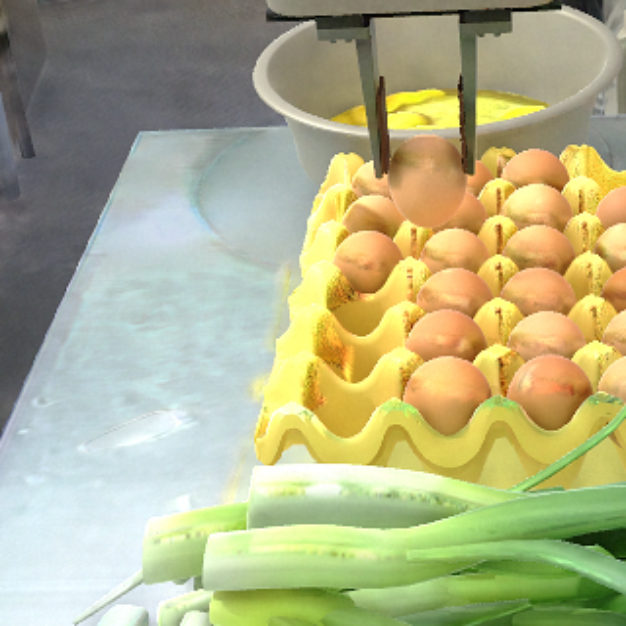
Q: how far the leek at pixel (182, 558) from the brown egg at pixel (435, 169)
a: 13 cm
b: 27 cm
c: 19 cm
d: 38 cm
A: b: 27 cm
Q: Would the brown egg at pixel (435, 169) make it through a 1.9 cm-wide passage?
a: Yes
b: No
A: b: No
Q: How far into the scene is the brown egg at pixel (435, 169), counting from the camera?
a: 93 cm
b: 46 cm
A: a: 93 cm
